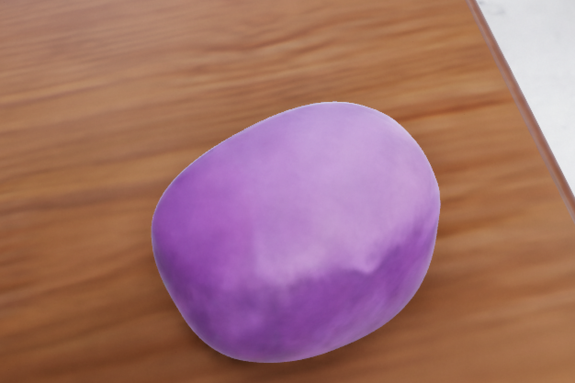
the purple rounded toy width (real) (inches): 2.5
lens-to-purple rounded toy distance (inches): 4.8
